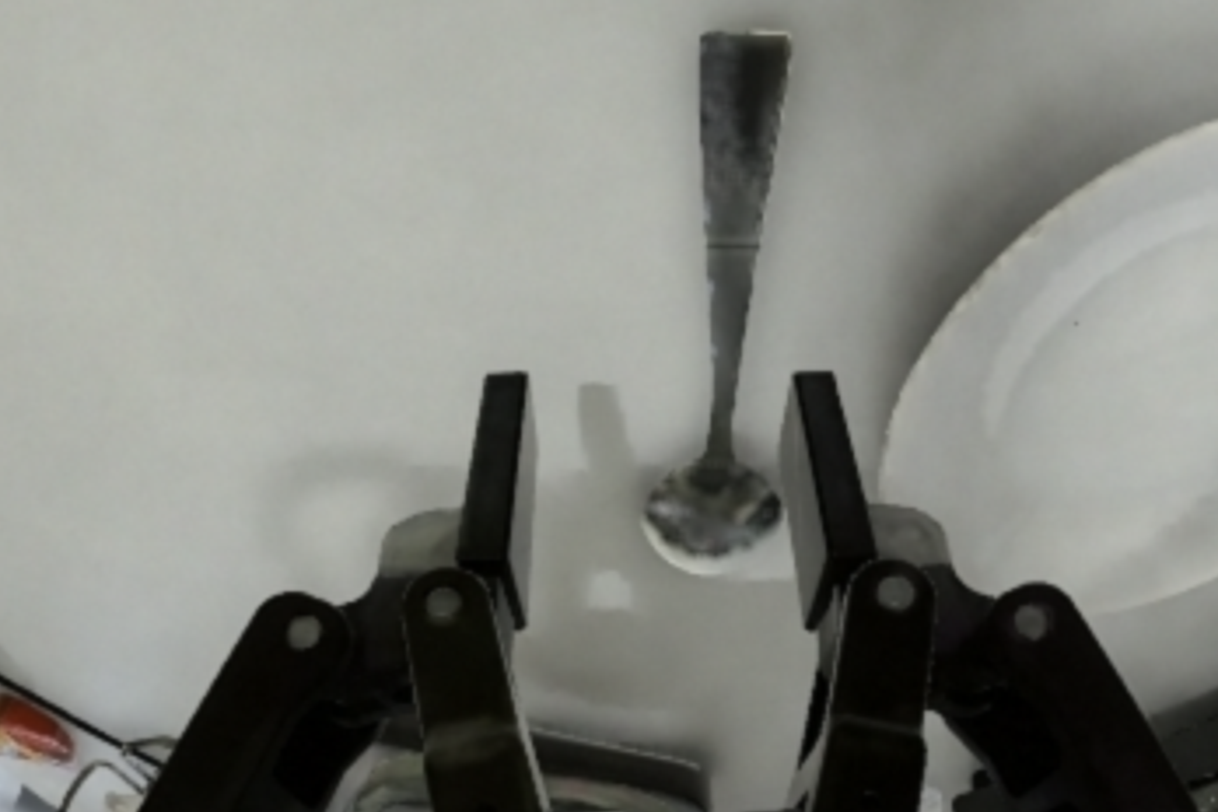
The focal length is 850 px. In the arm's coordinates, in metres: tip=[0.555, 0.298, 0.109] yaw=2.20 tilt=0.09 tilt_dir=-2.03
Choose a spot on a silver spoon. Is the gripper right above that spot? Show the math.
Silver spoon: at (747, 92)
Going straight down, the gripper lands at: (659, 271)
Offset right in the image ≈ 0.014 m
Offset up in the image ≈ 0.042 m
Image right, in the arm's axes = (cos(yaw), sin(yaw)) = (cos(2.20), sin(2.20)) = (-0.589, 0.808)
Image up, in the arm's axes = (-sin(yaw), cos(yaw)) = (-0.808, -0.589)
Move = offset right · image right + offset up · image up = 0.014 · (-0.589, 0.808) + 0.042 · (-0.808, -0.589) = (-0.042, -0.013) m
Target = tip + move = (0.555, 0.298) + (-0.042, -0.013) = (0.513, 0.285) m
Distance to move = √((-0.042)² + (-0.013)²) = 0.044 m
Lined up (within 0.02 m)? 0.044 ≥ 0.02, so no
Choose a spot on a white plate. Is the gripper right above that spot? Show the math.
White plate: at (1090, 470)
Going straight down, the gripper lands at: (659, 271)
Offset right in the image ≈ 0.121 m
Offset up in the image ≈ -0.061 m
Image right, in the arm's axes = (cos(yaw), sin(yaw)) = (cos(2.20), sin(2.20)) = (-0.589, 0.808)
Image up, in the arm's axes = (-sin(yaw), cos(yaw)) = (-0.808, -0.589)
Move = offset right · image right + offset up · image up = 0.121 · (-0.589, 0.808) + (-0.061) · (-0.808, -0.589) = (-0.022, 0.134) m
Target = tip + move = (0.555, 0.298) + (-0.022, 0.134) = (0.533, 0.432) m
Distance to move = √((-0.022)² + 0.134²) = 0.136 m
Lined up (within 0.02 m)? 0.136 ≥ 0.02, so no
